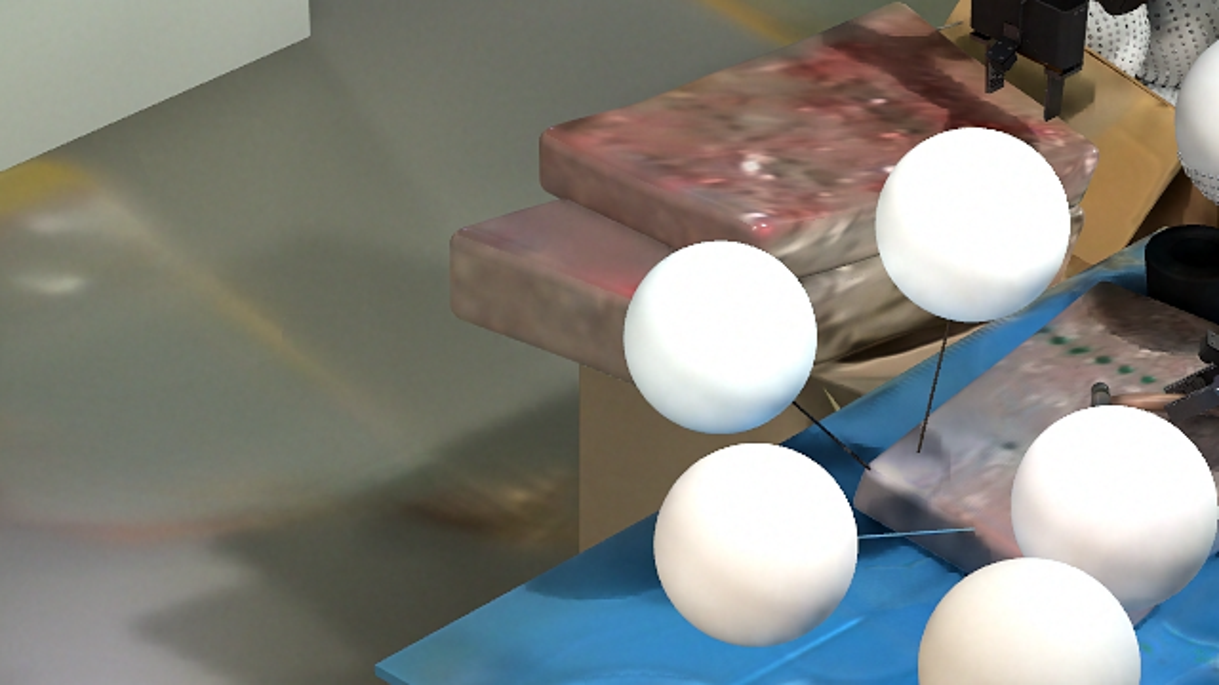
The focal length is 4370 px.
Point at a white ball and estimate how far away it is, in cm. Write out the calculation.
Position in the image: (1098, 497)
Endpoints: (1026, 452), (1211, 551)
Size in pixels = √((1211 - 1026)² + (551 - 452)²) = 210 px
Physical size ≈ 19.7 cm
Depth = focal length · physical size / size in pixels = 4370 · 19.7 / 210 = 409.9 cm
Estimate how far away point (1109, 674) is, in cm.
378.5
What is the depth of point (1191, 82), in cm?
458.5
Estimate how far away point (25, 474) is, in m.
5.840
